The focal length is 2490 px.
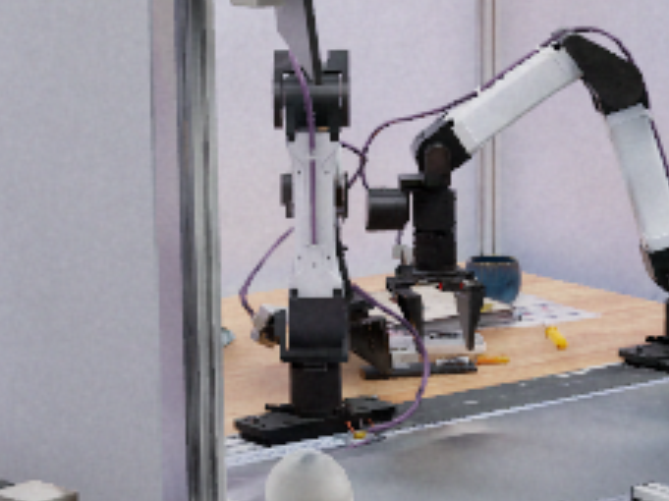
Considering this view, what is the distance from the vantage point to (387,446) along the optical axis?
2874mm

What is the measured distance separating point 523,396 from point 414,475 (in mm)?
397

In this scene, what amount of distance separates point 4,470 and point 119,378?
291mm

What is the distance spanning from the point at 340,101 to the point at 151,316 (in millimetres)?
523

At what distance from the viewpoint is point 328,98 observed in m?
2.905

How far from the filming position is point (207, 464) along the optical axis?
252.3 cm

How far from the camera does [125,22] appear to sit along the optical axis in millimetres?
2459

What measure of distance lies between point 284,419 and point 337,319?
0.437 feet

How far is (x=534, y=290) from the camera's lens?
12.515 ft

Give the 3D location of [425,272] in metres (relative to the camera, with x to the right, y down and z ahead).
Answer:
(0.119, 0.029, 3.251)

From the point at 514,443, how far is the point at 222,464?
0.474m

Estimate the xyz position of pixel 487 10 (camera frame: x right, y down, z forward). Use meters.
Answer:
(0.248, -0.389, 4.021)

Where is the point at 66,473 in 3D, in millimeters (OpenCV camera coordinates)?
(-286, 237, 2656)

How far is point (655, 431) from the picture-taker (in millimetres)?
2931

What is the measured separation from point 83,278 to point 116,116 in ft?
0.624

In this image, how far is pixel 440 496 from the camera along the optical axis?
8.743 feet

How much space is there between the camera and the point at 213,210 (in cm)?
248.9

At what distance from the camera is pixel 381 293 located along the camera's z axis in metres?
3.680
